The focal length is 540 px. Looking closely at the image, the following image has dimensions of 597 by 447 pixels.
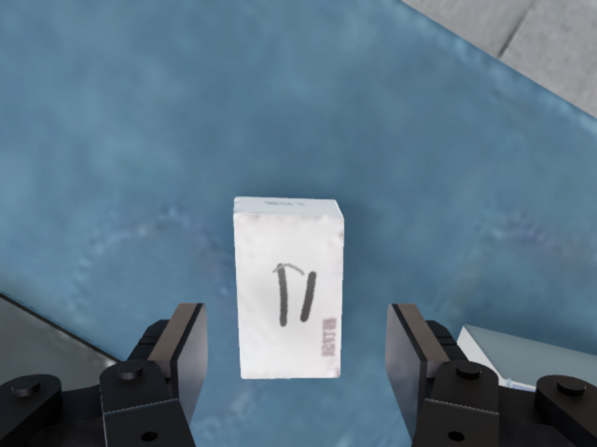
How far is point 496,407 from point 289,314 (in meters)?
0.09

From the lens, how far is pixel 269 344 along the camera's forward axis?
0.19 metres

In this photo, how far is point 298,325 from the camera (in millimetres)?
185

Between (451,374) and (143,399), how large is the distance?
0.200 feet

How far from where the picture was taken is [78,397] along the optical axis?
0.11m

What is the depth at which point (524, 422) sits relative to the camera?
104 mm

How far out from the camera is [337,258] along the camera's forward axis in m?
0.18

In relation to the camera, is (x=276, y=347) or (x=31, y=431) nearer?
(x=31, y=431)

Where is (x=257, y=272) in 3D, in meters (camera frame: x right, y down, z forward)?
(-0.013, 0.016, 0.180)

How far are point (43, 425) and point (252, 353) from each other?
9.3 centimetres

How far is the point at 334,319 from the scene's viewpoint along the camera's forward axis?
185 mm

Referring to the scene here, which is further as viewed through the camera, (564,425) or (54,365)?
(54,365)

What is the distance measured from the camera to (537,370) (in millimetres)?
192

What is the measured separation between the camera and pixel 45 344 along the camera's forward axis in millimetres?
214

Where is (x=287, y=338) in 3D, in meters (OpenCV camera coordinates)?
(-0.004, 0.040, 0.186)

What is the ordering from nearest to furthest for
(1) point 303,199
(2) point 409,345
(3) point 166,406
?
(3) point 166,406 → (2) point 409,345 → (1) point 303,199

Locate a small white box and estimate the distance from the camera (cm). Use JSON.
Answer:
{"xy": [271, 274], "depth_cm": 18.1}

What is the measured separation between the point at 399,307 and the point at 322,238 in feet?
0.13
